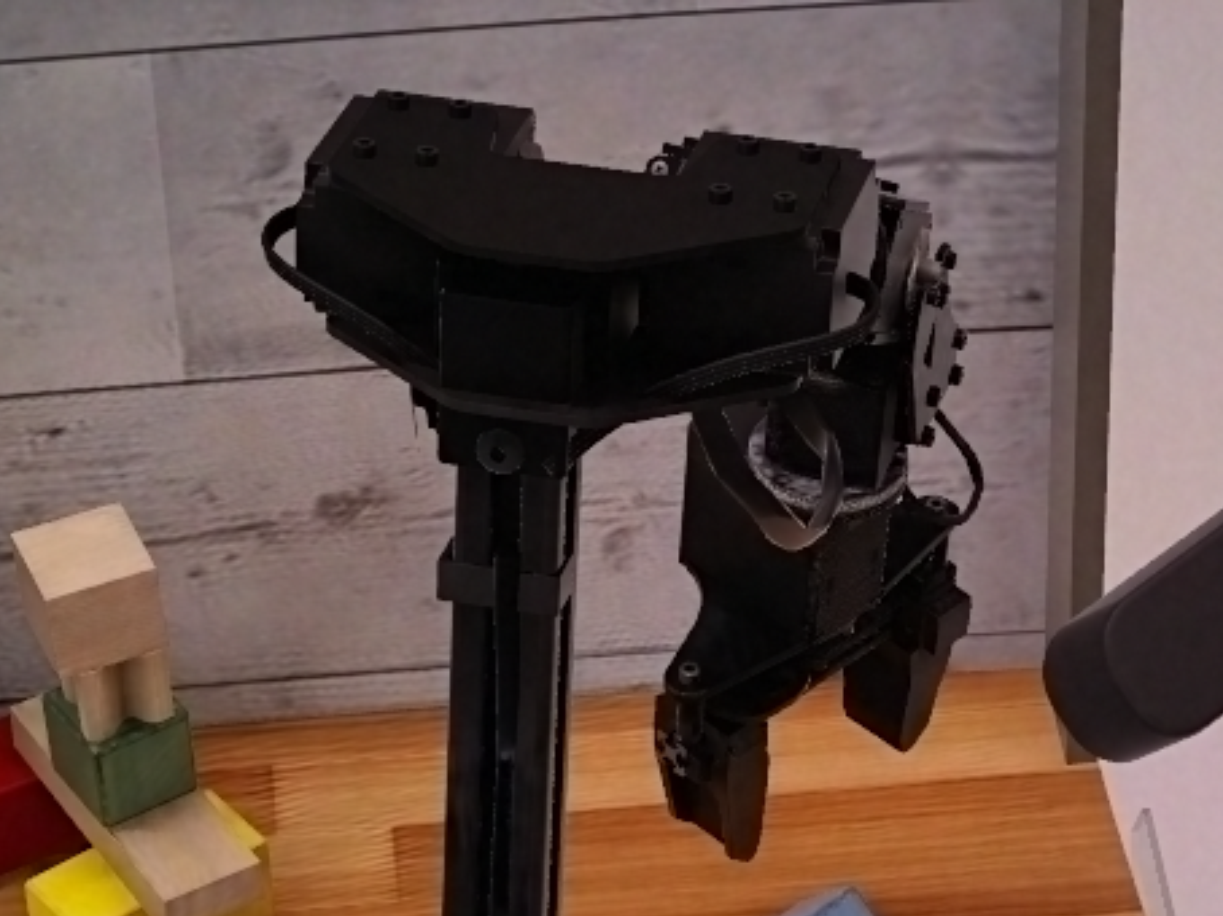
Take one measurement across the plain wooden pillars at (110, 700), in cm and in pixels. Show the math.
Physical size ≈ 2.5 cm
Opposite edges: (78, 710), (169, 683)
Size in pixels = √((169 − 78)² + (710 − 683)²) = 95 px
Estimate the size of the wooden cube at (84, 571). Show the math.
Physical size ≈ 3.9 cm
Opposite edges: (69, 517), (110, 662)
Size in pixels = √((110 − 69)² + (662 − 517)²) = 151 px
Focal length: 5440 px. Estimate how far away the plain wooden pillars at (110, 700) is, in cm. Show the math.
Depth = focal length × physical size ÷ size in pixels = 5440 × 2.5 ÷ 95 = 143.2 cm
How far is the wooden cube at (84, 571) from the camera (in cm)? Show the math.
Depth = focal length × physical size ÷ size in pixels = 5440 × 3.9 ÷ 151 = 140.5 cm
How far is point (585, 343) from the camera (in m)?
0.99
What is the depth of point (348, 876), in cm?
147.5
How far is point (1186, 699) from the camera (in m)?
0.96
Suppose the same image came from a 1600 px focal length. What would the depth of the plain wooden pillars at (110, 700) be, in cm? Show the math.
Depth = focal length × physical size ÷ size in pixels = 1600 × 2.5 ÷ 95 = 42.1 cm
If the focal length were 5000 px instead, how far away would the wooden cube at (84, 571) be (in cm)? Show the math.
Depth = focal length × physical size ÷ size in pixels = 5000 × 3.9 ÷ 151 = 129.1 cm
